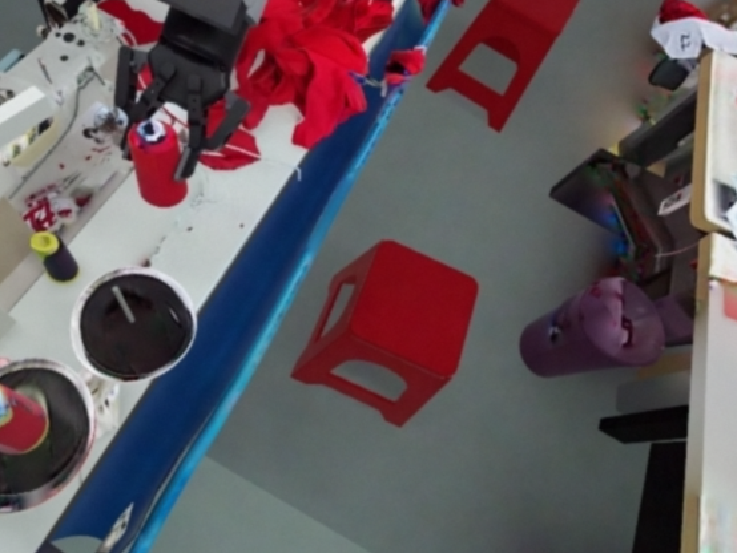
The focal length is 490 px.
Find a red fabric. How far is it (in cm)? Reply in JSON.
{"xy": [337, 85], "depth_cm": 98.3}
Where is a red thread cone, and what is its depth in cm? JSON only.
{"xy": [148, 136], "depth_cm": 46.4}
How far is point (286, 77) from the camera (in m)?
0.993
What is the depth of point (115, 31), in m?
0.732
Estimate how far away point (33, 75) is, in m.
0.673
